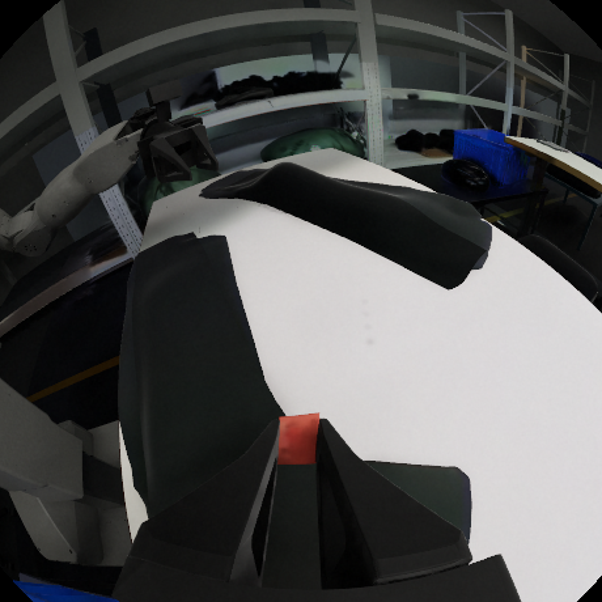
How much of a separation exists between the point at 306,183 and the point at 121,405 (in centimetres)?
41.3

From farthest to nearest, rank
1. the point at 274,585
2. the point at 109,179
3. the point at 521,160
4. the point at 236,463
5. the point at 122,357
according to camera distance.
1. the point at 521,160
2. the point at 109,179
3. the point at 122,357
4. the point at 274,585
5. the point at 236,463

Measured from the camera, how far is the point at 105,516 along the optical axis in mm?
489

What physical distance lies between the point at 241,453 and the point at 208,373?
7.9cm

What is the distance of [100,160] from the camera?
34.3cm

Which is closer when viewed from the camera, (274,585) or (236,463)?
(236,463)

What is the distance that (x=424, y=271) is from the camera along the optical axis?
0.292 meters

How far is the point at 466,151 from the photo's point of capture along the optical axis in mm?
1124

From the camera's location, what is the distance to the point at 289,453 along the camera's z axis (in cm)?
9.9

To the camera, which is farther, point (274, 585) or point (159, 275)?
point (159, 275)

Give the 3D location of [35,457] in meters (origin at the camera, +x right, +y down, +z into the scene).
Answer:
(-0.549, 0.310, 0.301)

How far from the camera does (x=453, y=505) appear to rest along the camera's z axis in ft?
0.408

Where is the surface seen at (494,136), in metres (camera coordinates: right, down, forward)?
(1.213, -1.062, 1.210)

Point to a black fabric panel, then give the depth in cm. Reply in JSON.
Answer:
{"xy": [394, 224], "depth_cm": 33.2}

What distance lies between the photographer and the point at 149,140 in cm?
28.9

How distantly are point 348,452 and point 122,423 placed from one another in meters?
0.237

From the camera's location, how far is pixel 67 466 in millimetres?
378

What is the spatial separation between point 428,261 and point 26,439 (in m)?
0.784
